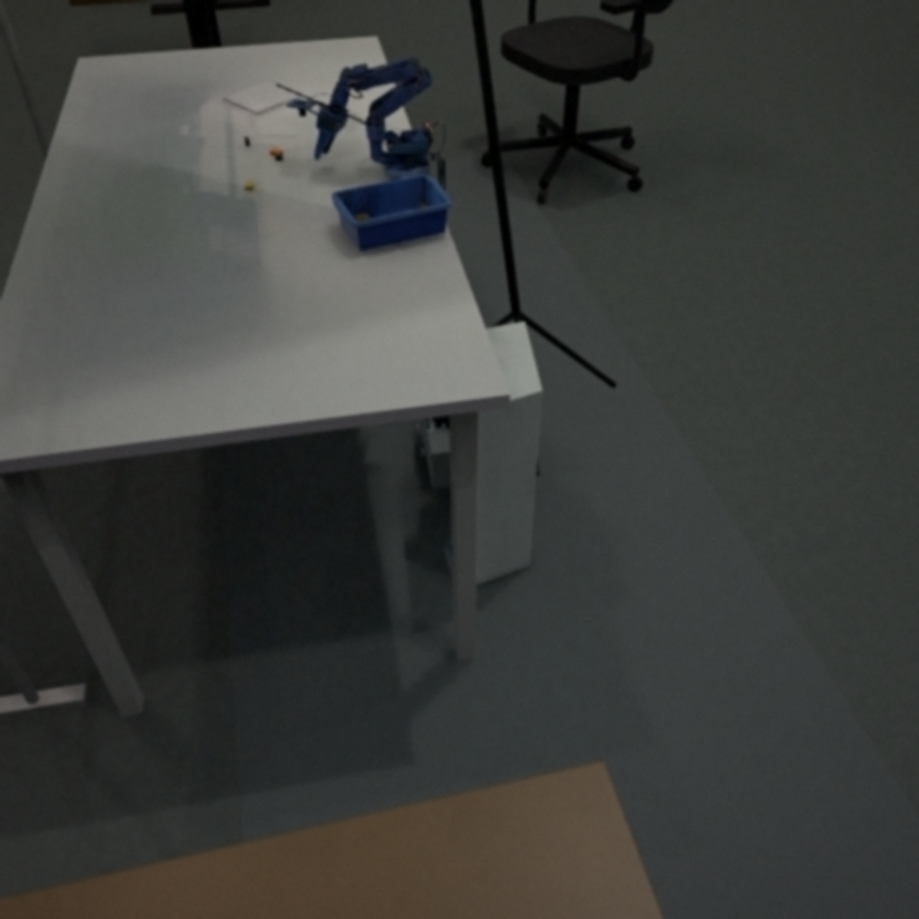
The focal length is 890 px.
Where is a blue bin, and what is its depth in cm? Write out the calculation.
Location: (388, 224)
Endpoints: (340, 223), (449, 199)
Apparent span = sqrt((449 - 340)**2 + (223 - 199)**2) = 112 px
Real span ~ 21.2 cm
Depth = focal length * real span / apparent span = 890 * 21.2 / 112 = 168.5 cm
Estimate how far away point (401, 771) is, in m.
1.689
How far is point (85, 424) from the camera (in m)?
1.296
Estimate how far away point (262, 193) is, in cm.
181.0
